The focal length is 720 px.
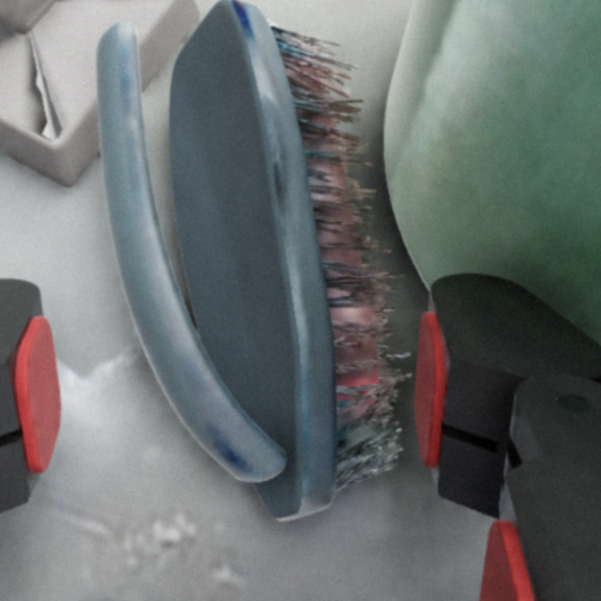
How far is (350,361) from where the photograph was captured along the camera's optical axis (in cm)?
21.6

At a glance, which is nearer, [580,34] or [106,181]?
[580,34]

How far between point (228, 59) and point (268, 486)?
0.133 metres

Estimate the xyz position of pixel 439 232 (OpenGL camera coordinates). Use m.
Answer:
(0.043, 0.021, -0.227)

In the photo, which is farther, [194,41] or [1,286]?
[194,41]

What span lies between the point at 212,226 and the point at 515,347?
0.110 meters

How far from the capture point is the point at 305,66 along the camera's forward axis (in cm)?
23.6

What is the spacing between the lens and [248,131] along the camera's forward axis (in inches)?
8.51

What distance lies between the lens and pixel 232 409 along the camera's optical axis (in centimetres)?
19.1

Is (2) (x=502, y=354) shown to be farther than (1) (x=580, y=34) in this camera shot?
Yes

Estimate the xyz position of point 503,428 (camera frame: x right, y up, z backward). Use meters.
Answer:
(0.043, -0.027, -0.159)

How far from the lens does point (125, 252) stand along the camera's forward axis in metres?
0.196

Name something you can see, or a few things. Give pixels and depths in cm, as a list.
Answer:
- blue-grey scrub brush (254,139): 21.3 cm

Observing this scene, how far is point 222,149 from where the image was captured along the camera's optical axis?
23.2cm

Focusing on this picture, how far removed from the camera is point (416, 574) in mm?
235

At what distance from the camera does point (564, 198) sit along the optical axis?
15.8 centimetres

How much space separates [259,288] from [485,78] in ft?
0.283

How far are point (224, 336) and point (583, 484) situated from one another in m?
0.129
